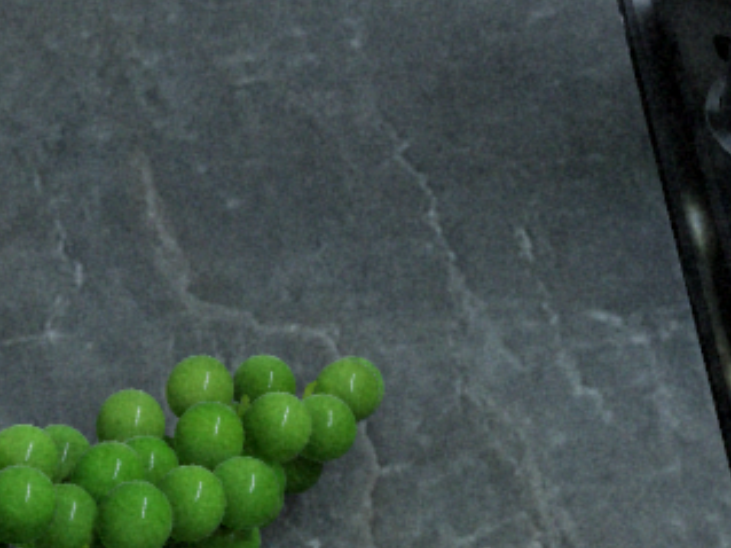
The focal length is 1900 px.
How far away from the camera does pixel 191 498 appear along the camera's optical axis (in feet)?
1.397

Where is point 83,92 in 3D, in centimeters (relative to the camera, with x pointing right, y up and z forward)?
(-9.6, 6.1, 64.2)

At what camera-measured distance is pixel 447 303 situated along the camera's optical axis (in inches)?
22.06

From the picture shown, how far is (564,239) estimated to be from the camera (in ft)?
1.914

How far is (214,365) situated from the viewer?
1.516 feet

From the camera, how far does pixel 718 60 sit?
63.2 centimetres

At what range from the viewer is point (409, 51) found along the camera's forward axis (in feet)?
2.178

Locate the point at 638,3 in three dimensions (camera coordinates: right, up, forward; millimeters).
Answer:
(98, 97, 685)

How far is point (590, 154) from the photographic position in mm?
617

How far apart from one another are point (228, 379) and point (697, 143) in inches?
8.33

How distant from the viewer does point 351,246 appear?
0.580m

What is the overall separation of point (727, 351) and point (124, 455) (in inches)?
7.66

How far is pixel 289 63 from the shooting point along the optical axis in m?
0.658

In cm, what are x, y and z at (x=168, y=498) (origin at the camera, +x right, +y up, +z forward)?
(-4.4, -5.0, 42.7)
